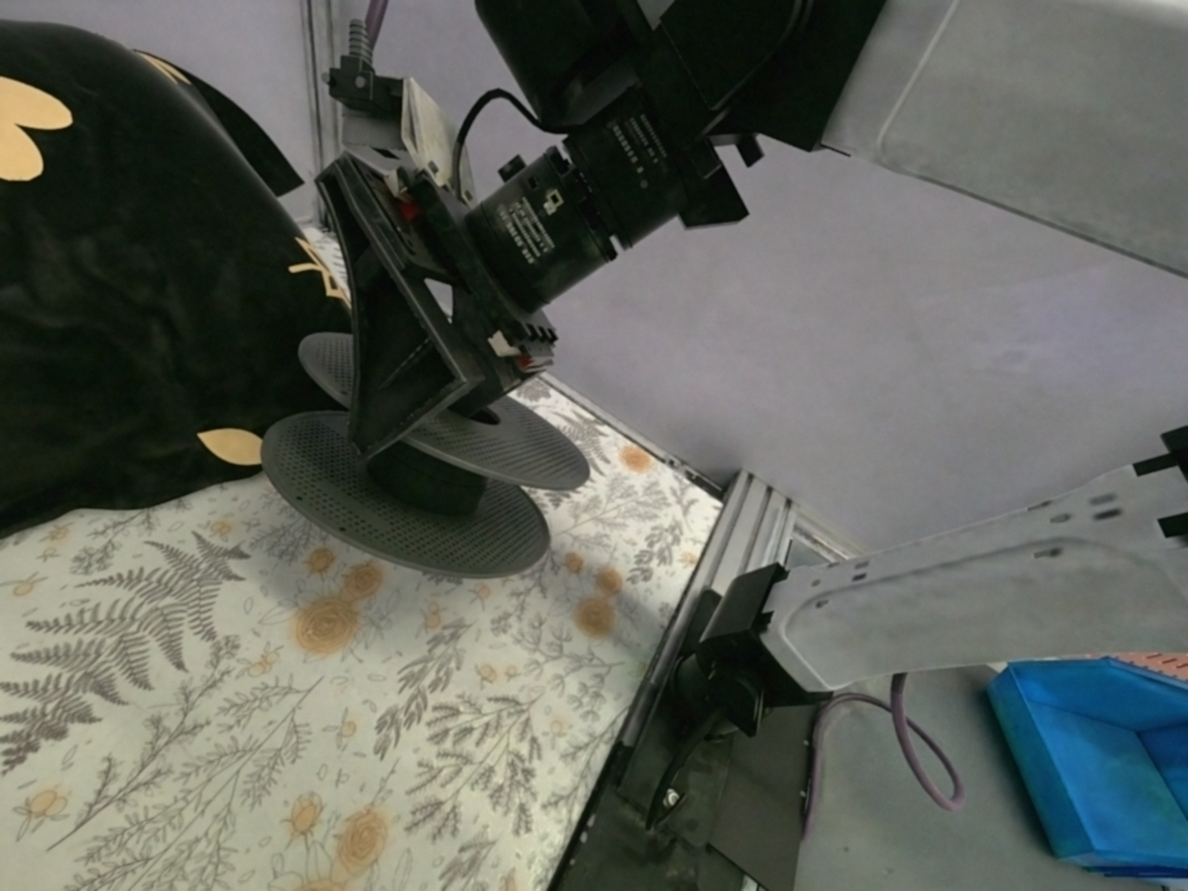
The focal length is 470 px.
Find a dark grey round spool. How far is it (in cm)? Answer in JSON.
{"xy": [445, 518], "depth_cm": 30.7}
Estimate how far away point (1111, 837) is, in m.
0.457
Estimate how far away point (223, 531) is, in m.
0.380
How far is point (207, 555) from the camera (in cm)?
36.5
